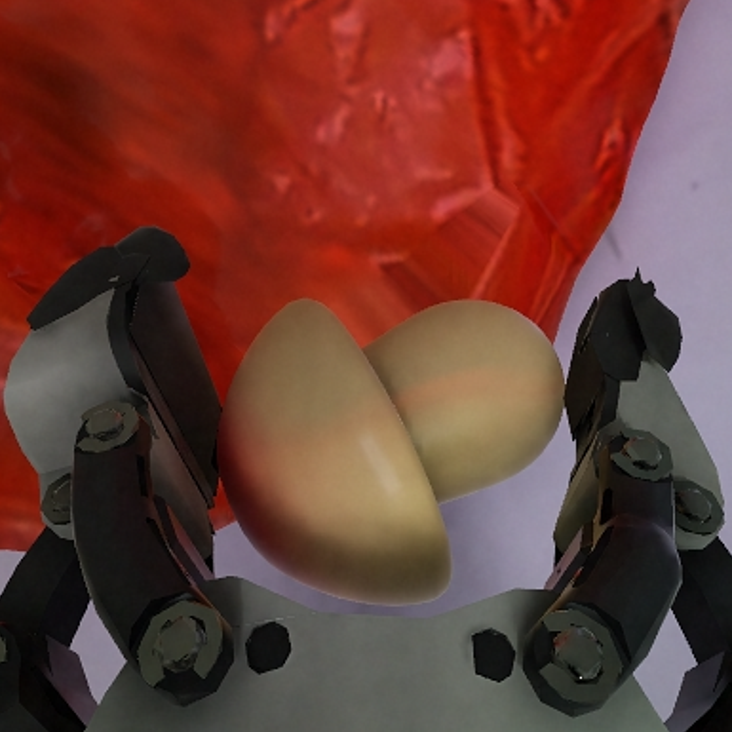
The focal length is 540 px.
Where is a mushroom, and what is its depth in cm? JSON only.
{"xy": [459, 386], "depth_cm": 10.3}
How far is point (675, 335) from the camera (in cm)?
10.0
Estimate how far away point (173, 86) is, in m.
0.209
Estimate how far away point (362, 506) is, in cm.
8.6
